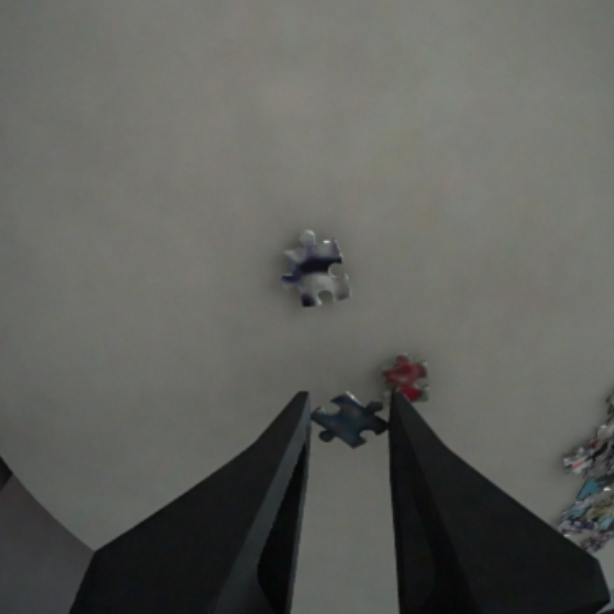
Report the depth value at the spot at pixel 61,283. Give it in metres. 0.131 metres
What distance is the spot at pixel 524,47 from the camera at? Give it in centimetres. 7.6 centimetres
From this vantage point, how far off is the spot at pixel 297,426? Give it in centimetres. 8.6 centimetres
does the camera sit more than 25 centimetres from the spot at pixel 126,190 No
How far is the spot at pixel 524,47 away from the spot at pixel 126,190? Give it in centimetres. 12.6 centimetres
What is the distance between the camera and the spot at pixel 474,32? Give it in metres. 0.077 metres
